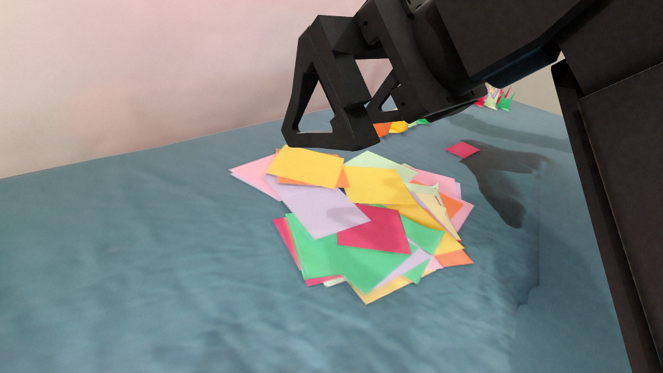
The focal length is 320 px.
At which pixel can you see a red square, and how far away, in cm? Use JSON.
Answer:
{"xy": [381, 234], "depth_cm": 32.0}

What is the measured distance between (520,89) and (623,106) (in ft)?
7.58

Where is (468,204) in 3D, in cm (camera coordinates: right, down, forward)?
(17.4, 2.3, 40.5)

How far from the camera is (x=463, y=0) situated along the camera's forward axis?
141 millimetres

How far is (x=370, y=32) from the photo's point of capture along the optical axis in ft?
0.53

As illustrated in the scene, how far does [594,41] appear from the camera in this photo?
12.4 cm

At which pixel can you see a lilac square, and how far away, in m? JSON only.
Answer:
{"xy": [320, 203], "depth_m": 0.346}

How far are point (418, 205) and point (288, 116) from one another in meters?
0.23

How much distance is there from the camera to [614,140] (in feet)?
0.34

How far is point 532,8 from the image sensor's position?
0.13 m

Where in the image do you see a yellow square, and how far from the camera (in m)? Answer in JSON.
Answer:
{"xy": [388, 188], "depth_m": 0.398}

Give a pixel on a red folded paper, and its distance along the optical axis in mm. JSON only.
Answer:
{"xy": [467, 149], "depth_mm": 568}

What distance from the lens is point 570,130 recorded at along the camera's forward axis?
0.414 feet

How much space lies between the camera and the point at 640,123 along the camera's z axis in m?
0.10

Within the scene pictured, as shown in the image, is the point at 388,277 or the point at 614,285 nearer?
the point at 614,285

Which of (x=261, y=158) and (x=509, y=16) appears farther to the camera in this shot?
(x=261, y=158)

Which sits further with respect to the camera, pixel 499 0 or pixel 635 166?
pixel 499 0

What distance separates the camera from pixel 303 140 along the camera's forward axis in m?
0.21

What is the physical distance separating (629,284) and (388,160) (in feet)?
1.28

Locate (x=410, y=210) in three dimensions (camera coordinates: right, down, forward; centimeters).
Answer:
(9.2, 2.8, 36.8)

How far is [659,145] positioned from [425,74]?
9.8 centimetres
